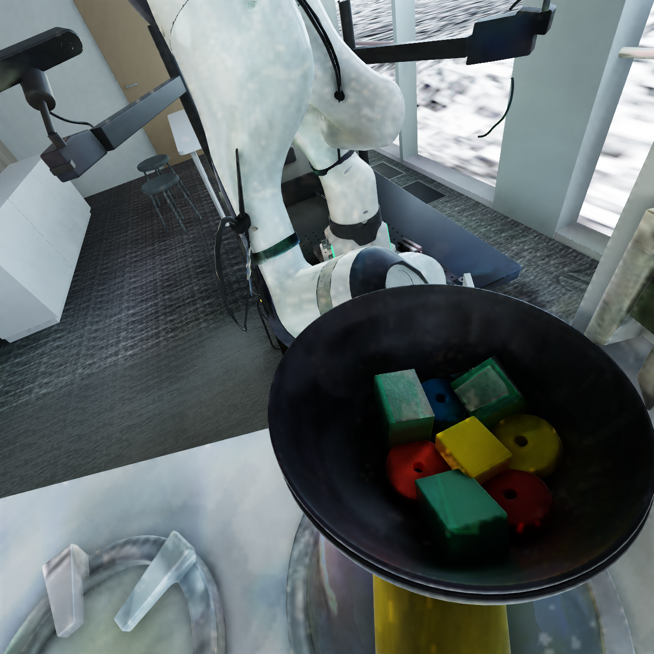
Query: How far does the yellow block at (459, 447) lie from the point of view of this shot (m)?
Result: 0.181
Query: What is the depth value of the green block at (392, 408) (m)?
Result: 0.192
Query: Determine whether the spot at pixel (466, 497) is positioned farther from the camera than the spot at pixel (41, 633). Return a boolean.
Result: false
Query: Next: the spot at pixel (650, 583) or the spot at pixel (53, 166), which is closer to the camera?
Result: spot at pixel (650, 583)
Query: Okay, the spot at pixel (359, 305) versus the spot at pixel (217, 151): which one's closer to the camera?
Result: spot at pixel (359, 305)
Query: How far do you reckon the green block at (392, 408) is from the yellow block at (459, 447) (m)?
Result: 0.040
